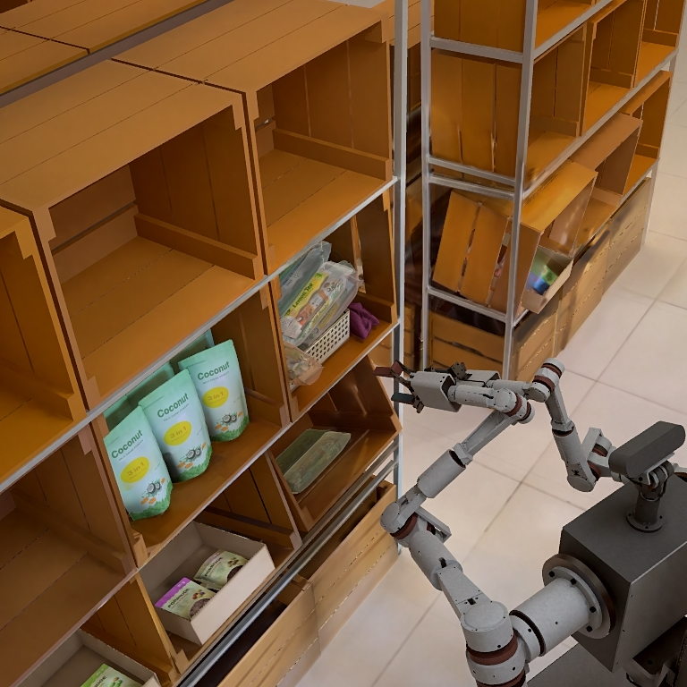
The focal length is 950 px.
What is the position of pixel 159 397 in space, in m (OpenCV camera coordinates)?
(-0.400, 0.118, 2.076)

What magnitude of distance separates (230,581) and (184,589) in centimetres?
15.6

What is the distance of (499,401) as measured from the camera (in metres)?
1.87

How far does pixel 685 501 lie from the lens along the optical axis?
1.80m

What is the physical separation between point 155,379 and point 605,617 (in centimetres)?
107.0

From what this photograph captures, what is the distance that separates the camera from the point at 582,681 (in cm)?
241.9

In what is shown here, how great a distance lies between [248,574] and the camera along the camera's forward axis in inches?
95.62

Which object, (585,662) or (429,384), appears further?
(585,662)

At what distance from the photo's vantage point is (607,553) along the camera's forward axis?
5.632 feet

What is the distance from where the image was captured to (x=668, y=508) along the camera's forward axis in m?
1.79

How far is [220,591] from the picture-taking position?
2361 millimetres

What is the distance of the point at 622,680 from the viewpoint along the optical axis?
2.42m

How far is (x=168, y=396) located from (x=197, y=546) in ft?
2.42

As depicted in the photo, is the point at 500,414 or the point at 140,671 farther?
the point at 140,671

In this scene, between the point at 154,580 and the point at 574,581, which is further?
the point at 154,580

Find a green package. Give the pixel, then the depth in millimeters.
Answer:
(314, 457), 2790 millimeters

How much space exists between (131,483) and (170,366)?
29.3 cm

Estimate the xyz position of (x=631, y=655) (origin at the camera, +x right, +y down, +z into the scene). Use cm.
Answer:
(55.5, 60.2, 184.0)
